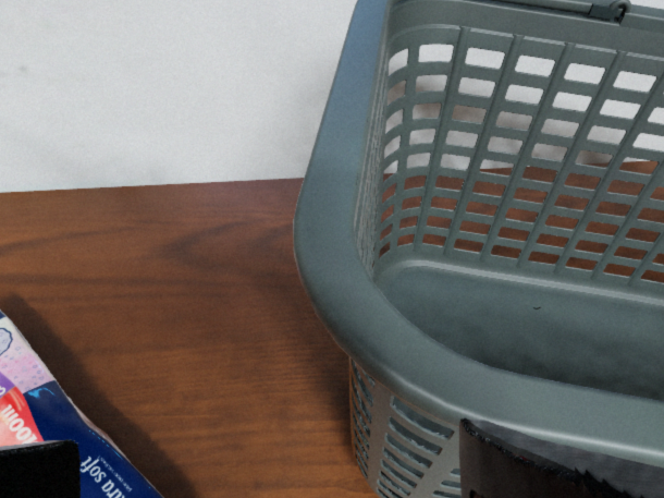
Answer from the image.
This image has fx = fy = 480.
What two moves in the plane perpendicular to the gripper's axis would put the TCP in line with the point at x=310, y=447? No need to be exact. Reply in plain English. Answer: Move 2 centimeters to the left and 13 centimeters down.
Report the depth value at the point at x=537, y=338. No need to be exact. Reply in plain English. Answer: About 43 centimeters.
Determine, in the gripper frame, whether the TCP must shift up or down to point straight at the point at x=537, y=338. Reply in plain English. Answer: In the end effector's frame, the vertical direction toward the point at x=537, y=338 is down.
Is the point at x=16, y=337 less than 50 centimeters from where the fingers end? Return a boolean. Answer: true
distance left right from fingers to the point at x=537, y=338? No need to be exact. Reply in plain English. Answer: Around 18 centimeters to the right.
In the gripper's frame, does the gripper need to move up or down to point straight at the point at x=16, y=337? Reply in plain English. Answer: In the gripper frame, the vertical direction toward the point at x=16, y=337 is down.
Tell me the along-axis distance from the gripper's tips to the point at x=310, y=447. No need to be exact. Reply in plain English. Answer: Still 29 centimeters.
